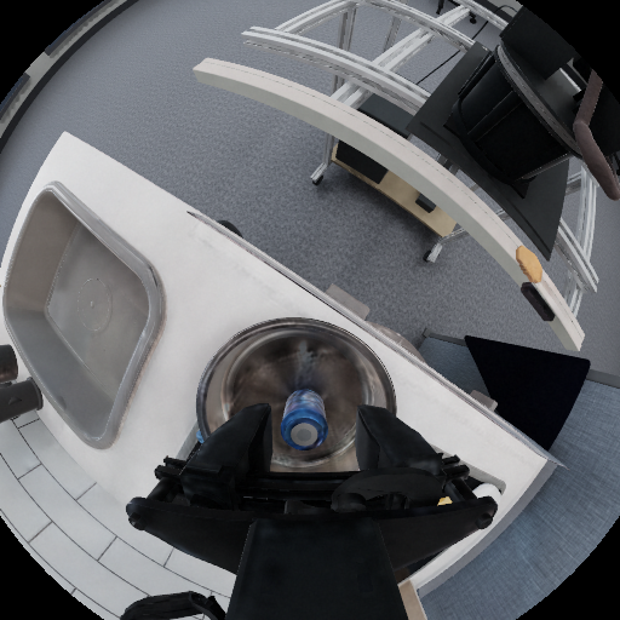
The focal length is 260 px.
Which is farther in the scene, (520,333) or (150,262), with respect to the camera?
(520,333)

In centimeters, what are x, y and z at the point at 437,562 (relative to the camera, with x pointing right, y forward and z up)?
(14.2, 15.9, -28.1)

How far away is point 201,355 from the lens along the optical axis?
150 millimetres

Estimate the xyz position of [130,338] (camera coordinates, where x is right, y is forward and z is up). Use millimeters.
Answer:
(-181, 212, -29)

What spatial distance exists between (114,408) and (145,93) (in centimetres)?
146.1

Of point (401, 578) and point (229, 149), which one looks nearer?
point (401, 578)

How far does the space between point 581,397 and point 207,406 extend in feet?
1.472

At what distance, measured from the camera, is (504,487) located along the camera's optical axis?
15.3 centimetres

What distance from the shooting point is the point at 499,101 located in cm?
8.9

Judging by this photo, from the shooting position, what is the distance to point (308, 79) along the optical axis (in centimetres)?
77.0

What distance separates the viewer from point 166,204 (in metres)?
0.148

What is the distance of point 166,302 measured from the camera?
148 millimetres

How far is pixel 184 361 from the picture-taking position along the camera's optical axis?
150mm

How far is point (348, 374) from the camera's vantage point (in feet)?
0.460

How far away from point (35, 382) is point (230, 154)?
2.935ft

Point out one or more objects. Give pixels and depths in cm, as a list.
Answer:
- blue can (311, 432): 10.4 cm

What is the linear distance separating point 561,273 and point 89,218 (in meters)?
1.545

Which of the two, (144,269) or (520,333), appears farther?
(520,333)
